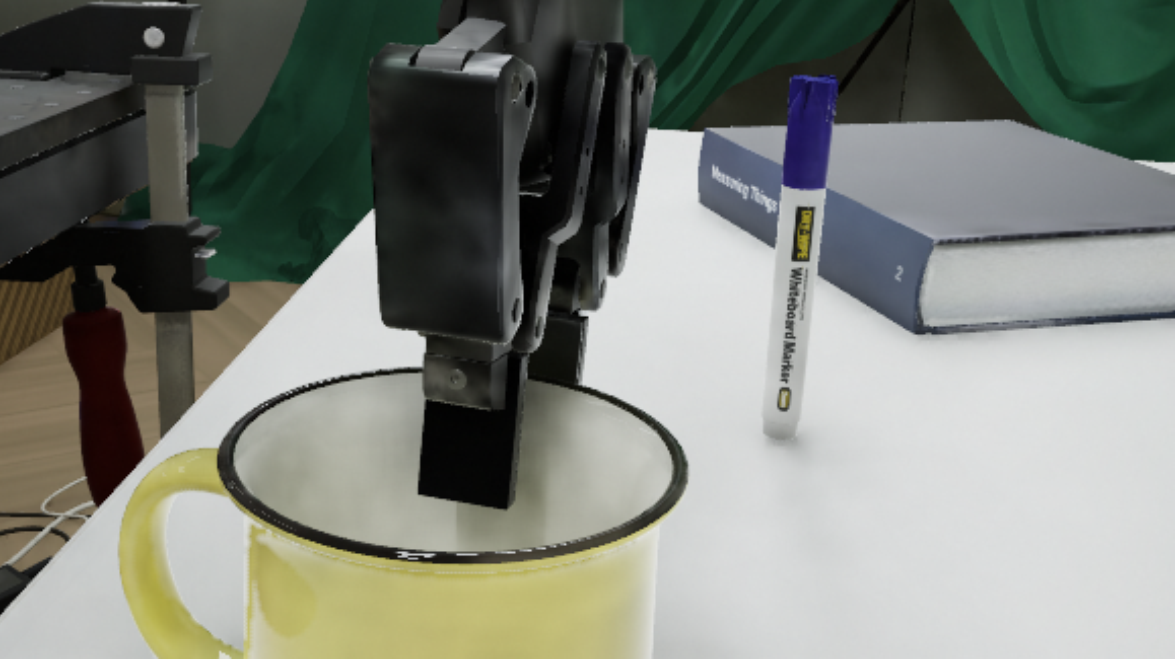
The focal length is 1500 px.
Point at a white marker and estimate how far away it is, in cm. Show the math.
Position in the image: (800, 262)
Edge pixels: (777, 439), (803, 191)
Size in the image = √((803 − 777)² + (439 − 191)²) = 249 px
True size ≈ 9.2 cm
Distance = focal length × true size / size in the image = 1500 × 9.2 / 249 = 55.4 cm
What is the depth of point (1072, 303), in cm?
68.6
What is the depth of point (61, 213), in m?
0.600
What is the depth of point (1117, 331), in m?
0.680
